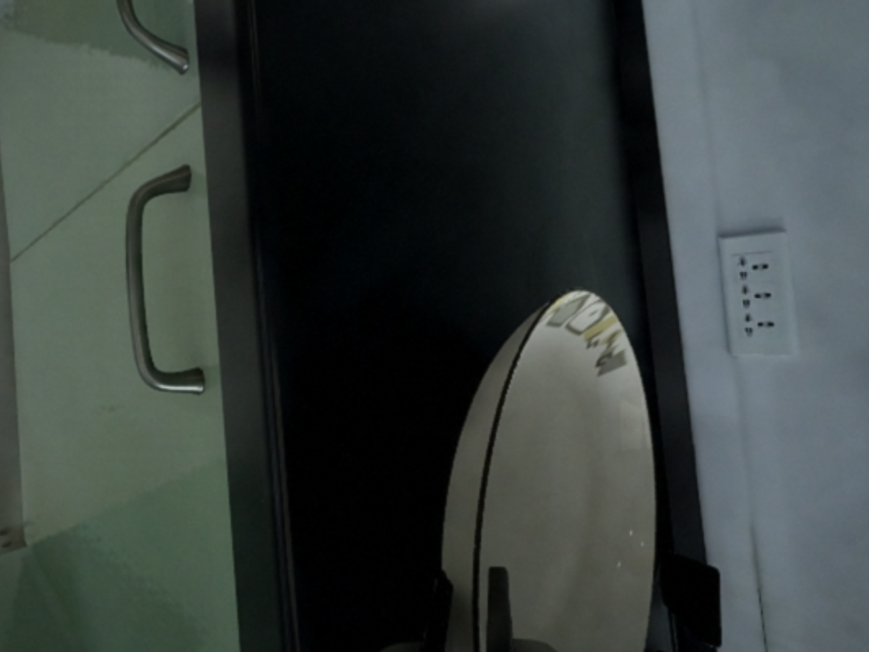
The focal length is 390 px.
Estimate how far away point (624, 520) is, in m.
0.253
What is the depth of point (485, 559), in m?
0.162
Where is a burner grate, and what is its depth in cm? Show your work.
Pixel: (701, 587)
Endpoints: (663, 602), (719, 599)
Size in the image = sqrt((719 - 663)**2 + (602 - 599)**2) = 56 px
Physical size ~ 5.6 cm
Depth = focal length * physical size / size in the image = 390 * 5.6 / 56 = 39.0 cm
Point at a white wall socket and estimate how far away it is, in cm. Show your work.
Pixel: (766, 254)
Endpoints: (751, 232), (765, 355)
Size in the image = sqrt((765 - 751)**2 + (355 - 232)**2) = 124 px
Physical size ~ 15.6 cm
Depth = focal length * physical size / size in the image = 390 * 15.6 / 124 = 49.1 cm
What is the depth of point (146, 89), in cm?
22.5
